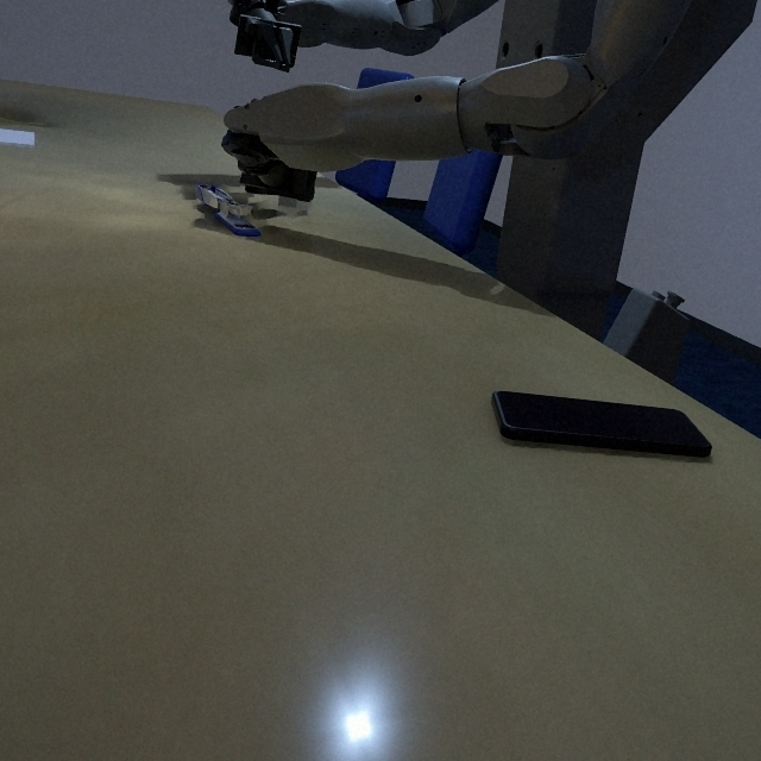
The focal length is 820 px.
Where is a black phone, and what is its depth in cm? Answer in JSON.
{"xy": [532, 419], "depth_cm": 58.2}
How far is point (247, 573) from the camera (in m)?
0.372
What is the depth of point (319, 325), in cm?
74.9
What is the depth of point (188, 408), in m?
0.532
